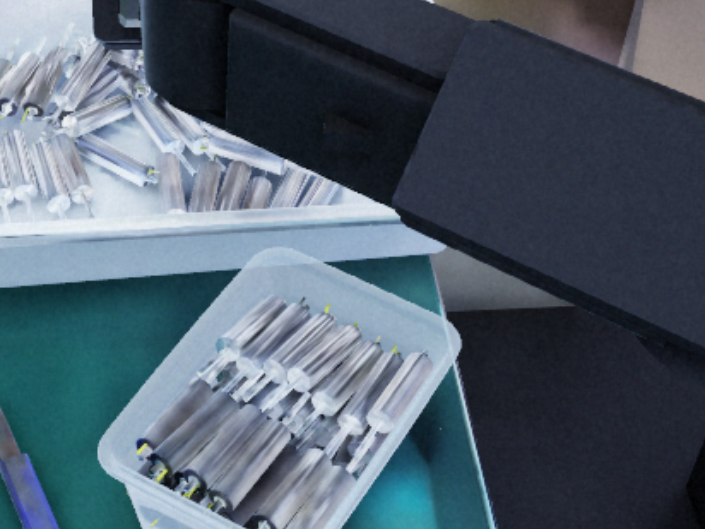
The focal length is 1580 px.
Q: Can you measure the silver metal cylinder at <204, 202> to the blue handled knife at <33, 509>? Tell me briefly.
A: 23.0 centimetres
Q: Looking at this photo, what's the depth of the blue handled knife at <33, 509>? Tell me briefly.
A: 80.0 centimetres.
Q: camera to the silver metal cylinder at <204, 202> distance pls
Tell me briefly.
A: The depth is 94.7 centimetres.
Q: Depth to the spot at <527, 170>, please. Tell me briefly.
A: 58.1 centimetres or so.
Q: Please report the distance between the lens and the spot at <512, 322>. Tell me briefly.
A: Its depth is about 160.5 centimetres.
Q: The spot at <88, 233> or the spot at <555, 322>, which one's closer? Tell me briefly.
A: It looks like the spot at <88, 233> is nearer.
Q: I'd like the distance from the camera to the spot at <620, 249>. Tell me briefly.
A: I'd say 56.8 centimetres.
Q: Estimate the camera's range to the spot at <367, 33>. Tell me briefly.
A: Approximately 63.1 centimetres.
